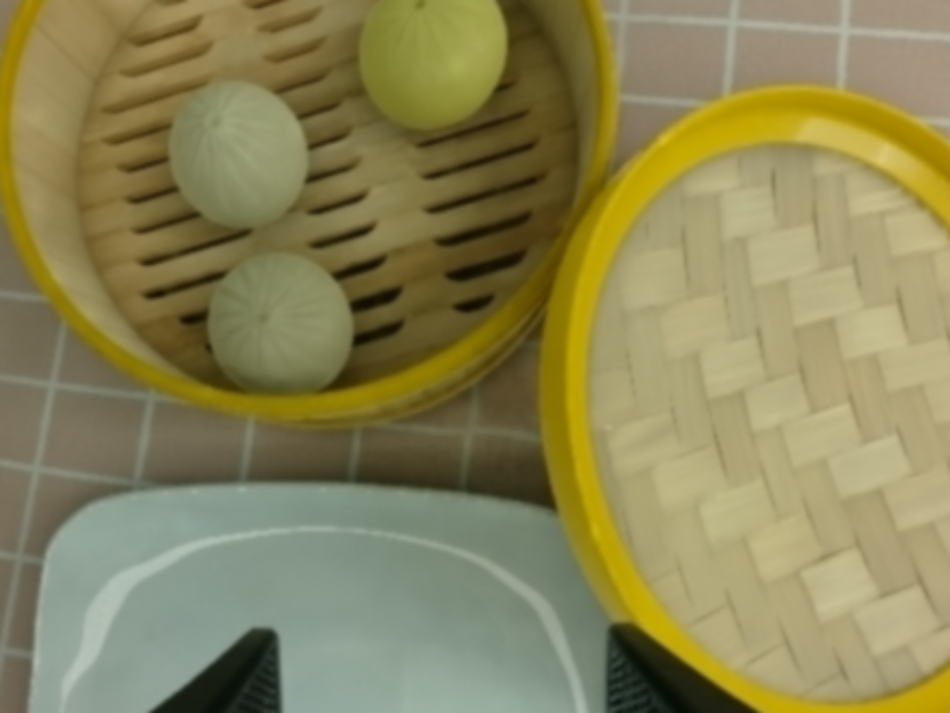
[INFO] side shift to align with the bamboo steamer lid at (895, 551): Right by 7 in.
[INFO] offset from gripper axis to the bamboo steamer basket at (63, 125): Left by 6 in; up by 6 in.
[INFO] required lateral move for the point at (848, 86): Right.
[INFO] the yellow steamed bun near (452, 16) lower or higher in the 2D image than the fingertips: Higher.
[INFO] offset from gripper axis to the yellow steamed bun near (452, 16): Right by 0 in; up by 7 in.
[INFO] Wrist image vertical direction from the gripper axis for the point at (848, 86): Up.
